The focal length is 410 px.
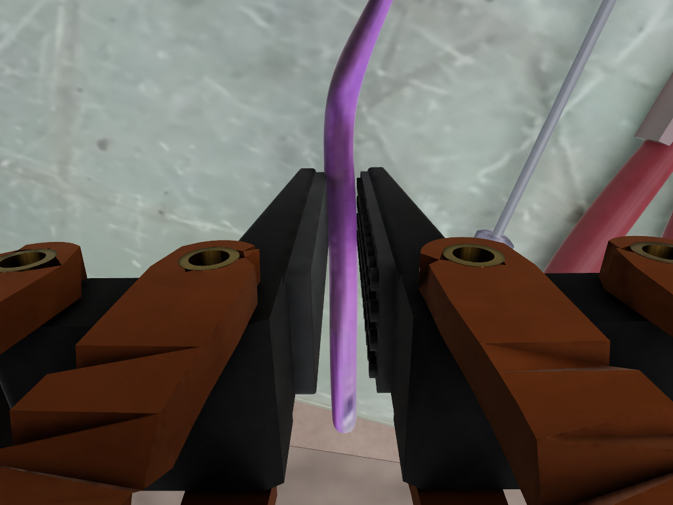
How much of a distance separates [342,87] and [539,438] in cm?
8.9

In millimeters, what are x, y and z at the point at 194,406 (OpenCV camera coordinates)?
(-9, 10, 26)

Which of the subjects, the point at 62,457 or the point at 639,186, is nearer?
the point at 62,457

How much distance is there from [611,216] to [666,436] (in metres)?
0.14

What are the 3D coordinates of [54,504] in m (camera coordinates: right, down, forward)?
(-0.012, 0.011, 0.018)

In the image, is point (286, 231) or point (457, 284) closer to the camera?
point (457, 284)

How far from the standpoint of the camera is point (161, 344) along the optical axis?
28mm

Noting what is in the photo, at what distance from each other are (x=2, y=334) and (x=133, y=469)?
0.88 inches

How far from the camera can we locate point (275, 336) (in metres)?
0.04

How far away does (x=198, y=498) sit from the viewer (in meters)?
0.05

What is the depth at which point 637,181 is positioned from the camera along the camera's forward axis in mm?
137

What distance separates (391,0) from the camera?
0.09m

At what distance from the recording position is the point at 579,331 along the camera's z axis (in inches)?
1.11

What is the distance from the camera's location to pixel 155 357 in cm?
2.6

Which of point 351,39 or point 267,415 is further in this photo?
point 351,39

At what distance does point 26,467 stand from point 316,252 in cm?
4.6

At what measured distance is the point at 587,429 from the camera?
0.067ft

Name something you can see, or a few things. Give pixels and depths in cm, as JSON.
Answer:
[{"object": "translucent purplish handled screwdriver", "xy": [533, 154], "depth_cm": 13.8}, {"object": "purple toothbrush", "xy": [344, 336], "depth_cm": 12.0}]
